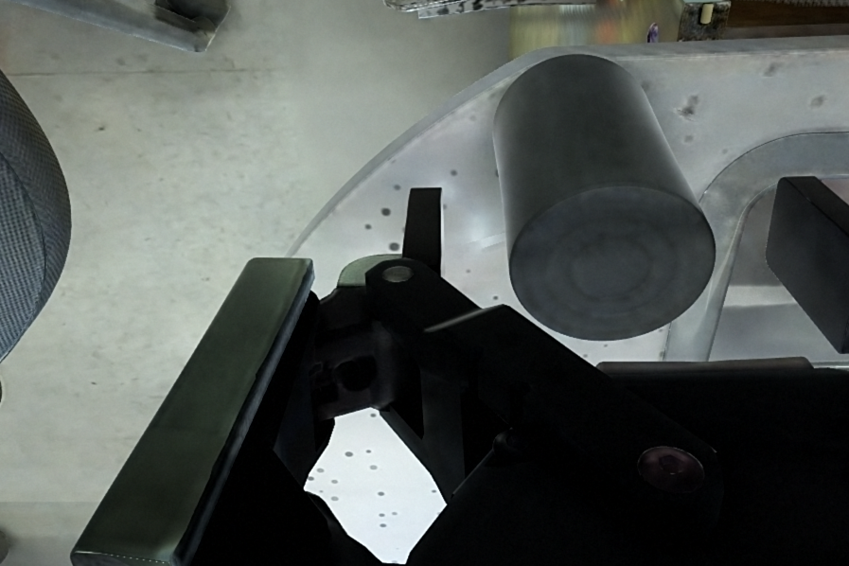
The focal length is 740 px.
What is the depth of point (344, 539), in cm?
8.0
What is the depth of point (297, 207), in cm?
89.7
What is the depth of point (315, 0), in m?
0.743
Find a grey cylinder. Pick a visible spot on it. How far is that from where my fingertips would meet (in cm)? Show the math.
Where the fingertips would meet: at (600, 199), depth ≈ 17.1 cm
Grey cylinder: at (574, 168), depth ≈ 14.9 cm
Forward = object depth - fingertip depth = 14.9 - 17.1 = -2.2 cm
Right of the fingertips ≈ -1.0 cm
Down from the fingertips ≈ -0.5 cm
Total distance = sqrt(forward^2 + right^2 + down^2) = sqrt((-2.2)^2 + (-1.0)^2 + (-0.5)^2) = 2.5 cm
